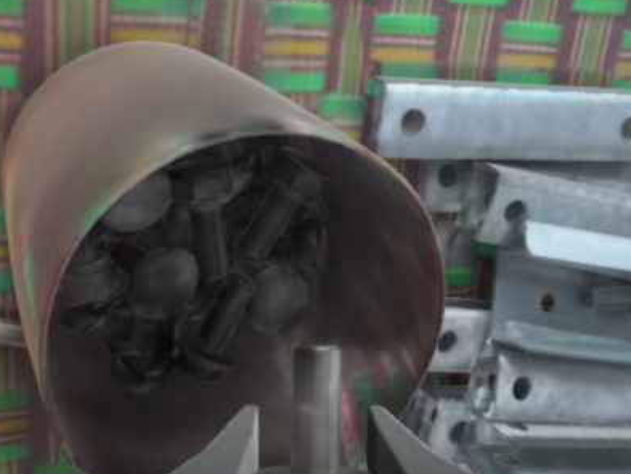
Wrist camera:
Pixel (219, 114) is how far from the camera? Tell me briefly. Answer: The range from the camera to pixel (219, 114) is 8 inches.
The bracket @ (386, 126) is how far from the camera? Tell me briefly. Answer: The range from the camera to the bracket @ (386, 126) is 13 inches.
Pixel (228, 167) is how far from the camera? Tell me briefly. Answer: The range from the camera to pixel (228, 167) is 10 inches.
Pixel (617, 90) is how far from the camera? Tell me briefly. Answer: The range from the camera to pixel (617, 90) is 15 inches.
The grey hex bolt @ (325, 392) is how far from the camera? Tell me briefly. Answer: The range from the camera to the grey hex bolt @ (325, 392) is 7 inches.
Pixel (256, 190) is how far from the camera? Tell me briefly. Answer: The range from the camera to pixel (256, 190) is 11 inches.
